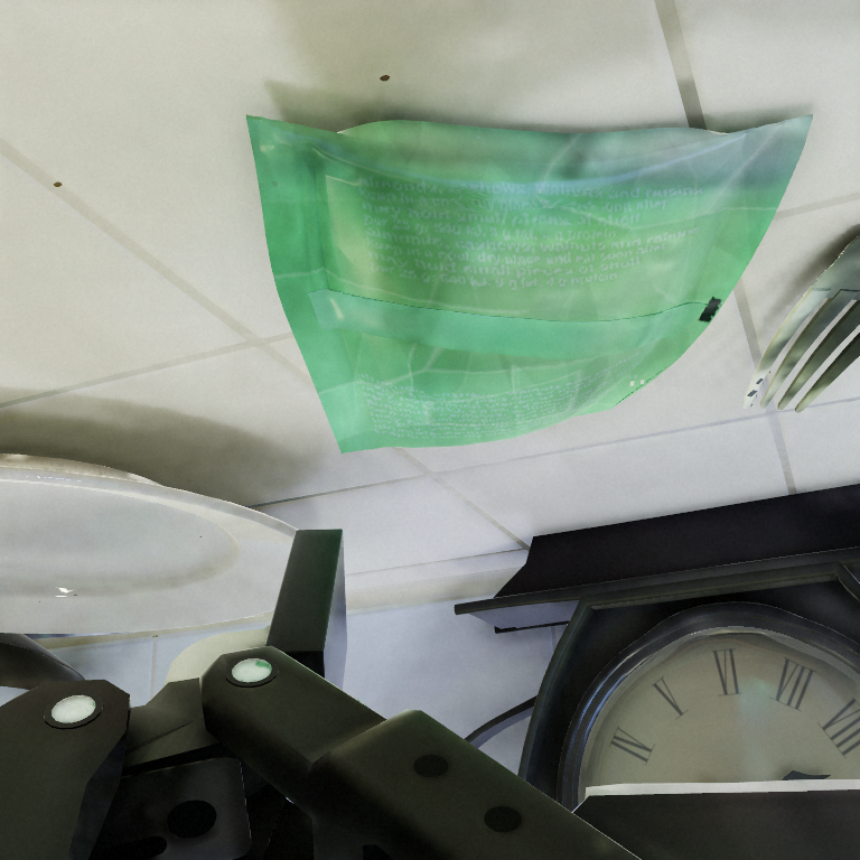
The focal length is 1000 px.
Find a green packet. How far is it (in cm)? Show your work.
Position in the image: (512, 330)
Endpoints: (275, 283), (736, 283)
Size in the image = 736 - 275 = 461 px
True size ≈ 9.0 cm
Distance from the camera = focal length * true size / size in the image = 1000 * 9.0 / 461 = 19.5 cm
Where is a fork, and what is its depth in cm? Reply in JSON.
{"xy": [844, 272], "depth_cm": 21.3}
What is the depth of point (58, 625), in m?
0.436
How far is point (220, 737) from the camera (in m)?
0.107
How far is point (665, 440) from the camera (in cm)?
32.2
